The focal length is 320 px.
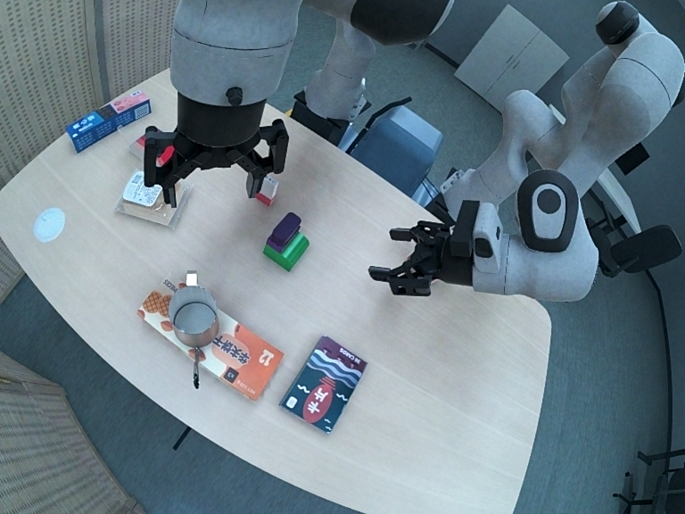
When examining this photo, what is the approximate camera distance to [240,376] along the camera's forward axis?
420mm

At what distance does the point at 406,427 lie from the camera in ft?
1.731

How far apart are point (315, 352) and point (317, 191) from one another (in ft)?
1.165

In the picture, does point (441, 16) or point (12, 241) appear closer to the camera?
point (441, 16)

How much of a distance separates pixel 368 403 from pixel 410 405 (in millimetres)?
91

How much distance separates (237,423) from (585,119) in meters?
0.863

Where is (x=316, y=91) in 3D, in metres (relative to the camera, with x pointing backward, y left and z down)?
(-0.778, 0.072, -0.452)

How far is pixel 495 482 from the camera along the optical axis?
53.1 cm

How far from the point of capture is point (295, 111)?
2.749ft

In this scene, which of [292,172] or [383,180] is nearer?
[292,172]

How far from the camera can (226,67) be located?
16.1 centimetres

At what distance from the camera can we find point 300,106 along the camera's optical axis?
0.819 metres

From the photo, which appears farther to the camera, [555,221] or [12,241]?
[12,241]

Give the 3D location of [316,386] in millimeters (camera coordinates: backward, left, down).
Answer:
(-489, 43, 214)

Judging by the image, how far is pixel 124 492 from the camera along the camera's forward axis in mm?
696

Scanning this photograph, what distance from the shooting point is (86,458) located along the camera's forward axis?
2.082ft

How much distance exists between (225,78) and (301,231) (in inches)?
18.39

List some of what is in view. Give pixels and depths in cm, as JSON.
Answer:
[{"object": "round disc", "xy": [50, 216], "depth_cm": 42.3}, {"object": "waffle cookie box", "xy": [240, 353], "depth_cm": 43.4}, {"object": "silver metal container", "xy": [189, 319], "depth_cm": 42.5}, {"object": "blue cookie box", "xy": [78, 133], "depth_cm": 46.6}]
